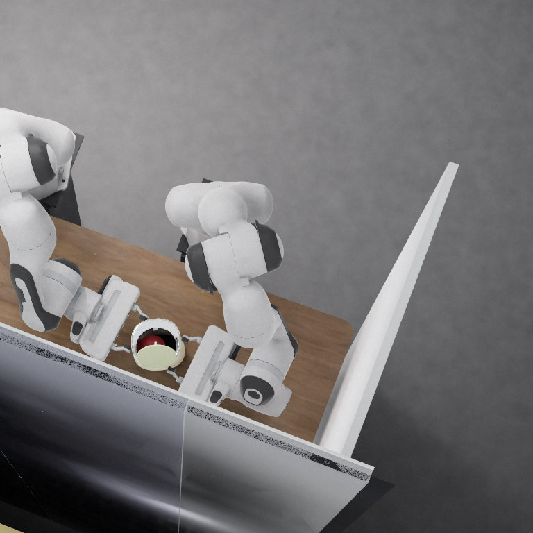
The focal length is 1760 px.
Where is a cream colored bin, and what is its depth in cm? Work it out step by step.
Location: (161, 356)
Endpoints: (157, 318), (157, 370)
Apparent span = 370 − 318 = 52 px
Real span ≈ 12.7 cm
Distance from the camera = focal length × real span / apparent span = 1760 × 12.7 / 52 = 429.8 cm
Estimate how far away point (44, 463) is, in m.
3.379
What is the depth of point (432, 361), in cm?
517.5
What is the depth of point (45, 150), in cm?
387.2
